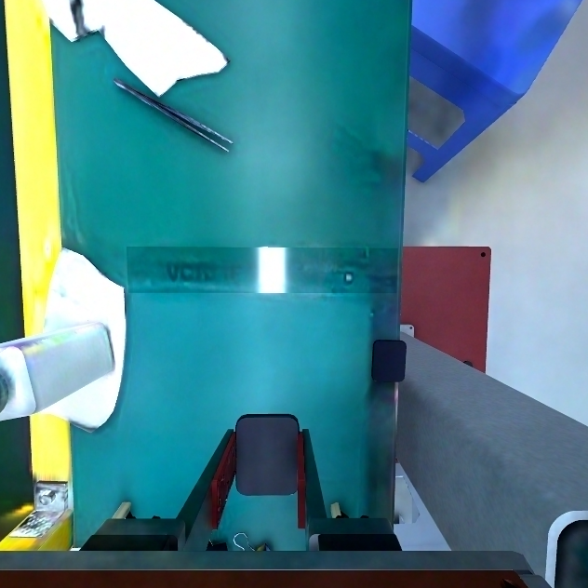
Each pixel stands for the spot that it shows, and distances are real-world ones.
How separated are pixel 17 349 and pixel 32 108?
241mm

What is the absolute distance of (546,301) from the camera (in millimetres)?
1071

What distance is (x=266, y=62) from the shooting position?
11.22 inches

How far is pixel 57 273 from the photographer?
291 millimetres

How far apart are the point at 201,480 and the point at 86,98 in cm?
35.4

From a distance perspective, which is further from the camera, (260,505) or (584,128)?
(584,128)

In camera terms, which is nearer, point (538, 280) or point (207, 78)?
point (207, 78)

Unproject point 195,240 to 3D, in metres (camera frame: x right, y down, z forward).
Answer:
(-0.100, -0.055, 0.296)

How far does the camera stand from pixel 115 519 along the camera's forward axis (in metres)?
0.092

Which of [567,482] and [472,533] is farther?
[472,533]

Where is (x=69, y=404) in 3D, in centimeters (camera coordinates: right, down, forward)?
(-23.2, 11.4, 30.2)

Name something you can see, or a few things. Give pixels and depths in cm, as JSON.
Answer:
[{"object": "crumpled white cloth", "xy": [155, 29], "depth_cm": 27.3}, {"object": "tweezers", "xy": [149, 100], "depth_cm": 28.1}]

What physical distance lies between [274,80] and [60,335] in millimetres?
303

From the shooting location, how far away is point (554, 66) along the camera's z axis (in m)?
1.009

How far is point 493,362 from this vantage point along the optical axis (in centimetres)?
108.3

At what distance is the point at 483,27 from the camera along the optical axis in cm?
56.8

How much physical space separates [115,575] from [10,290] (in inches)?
13.53

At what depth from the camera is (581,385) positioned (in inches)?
43.26
